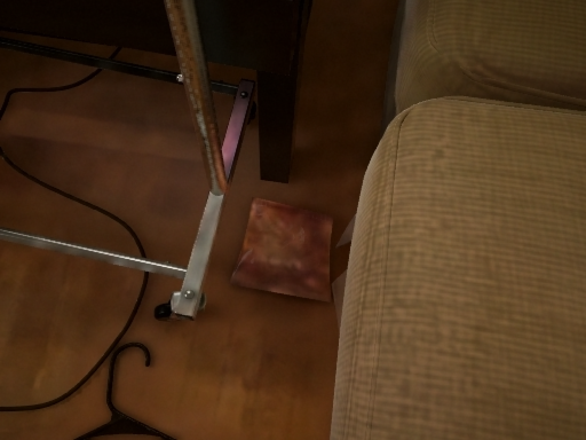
How far does the camera sit from the surface at (441, 24), in millimeters?
Answer: Approximately 423 mm
Estimate the camera's range to the clothes rack at (243, 108). Give it in millimeters.
Answer: Approximately 768 mm
Guess how far the reddish square at (293, 262) is from the lens. Give it in millimeters.
Answer: Approximately 786 mm
Estimate how far from the lens the surface at (264, 152) is. Give it in millimeters.
Answer: Approximately 780 mm
Which of these is closer to the viewer: the surface at (408, 141) or the surface at (86, 417)?
Answer: The surface at (408, 141)
